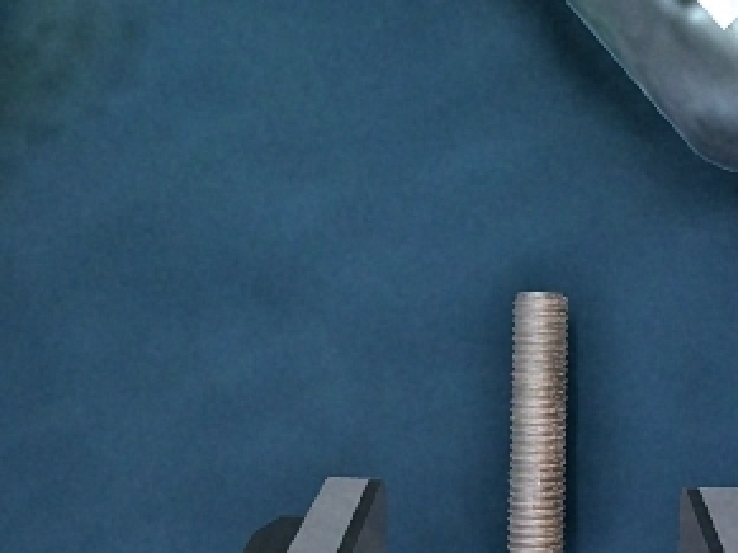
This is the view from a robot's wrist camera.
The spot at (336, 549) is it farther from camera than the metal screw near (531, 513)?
nope
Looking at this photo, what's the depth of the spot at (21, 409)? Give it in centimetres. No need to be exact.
19 centimetres
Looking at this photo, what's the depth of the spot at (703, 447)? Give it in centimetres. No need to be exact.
18 centimetres
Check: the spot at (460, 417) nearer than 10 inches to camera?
yep
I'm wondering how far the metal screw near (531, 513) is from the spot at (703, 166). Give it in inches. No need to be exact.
2 inches
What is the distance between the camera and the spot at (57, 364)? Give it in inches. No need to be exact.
7 inches
